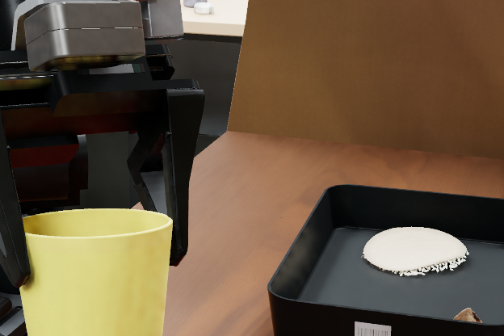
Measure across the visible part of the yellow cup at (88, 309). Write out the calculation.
Actual size ≈ 6.5 cm
Edges: (22, 306), (164, 313)
Size in the image = √((164 - 22)² + (313 - 306)²) = 142 px
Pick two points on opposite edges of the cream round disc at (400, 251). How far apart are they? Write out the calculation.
Actual size ≈ 9.0 cm
Edges: (363, 251), (467, 251)
Size in the image = 467 - 363 = 104 px
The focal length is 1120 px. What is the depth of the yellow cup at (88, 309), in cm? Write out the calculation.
Distance from the camera = focal length × actual size / size in the image = 1120 × 6.5 / 142 = 51.3 cm
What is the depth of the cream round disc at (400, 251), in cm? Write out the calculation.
Distance from the camera = focal length × actual size / size in the image = 1120 × 9.0 / 104 = 96.9 cm
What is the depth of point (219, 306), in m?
0.907
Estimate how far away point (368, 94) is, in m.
1.294
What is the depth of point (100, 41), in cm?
45.4
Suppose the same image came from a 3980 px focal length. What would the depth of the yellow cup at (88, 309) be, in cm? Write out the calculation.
Distance from the camera = focal length × actual size / size in the image = 3980 × 6.5 / 142 = 182.2 cm
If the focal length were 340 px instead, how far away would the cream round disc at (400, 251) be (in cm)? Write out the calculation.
Distance from the camera = focal length × actual size / size in the image = 340 × 9.0 / 104 = 29.4 cm
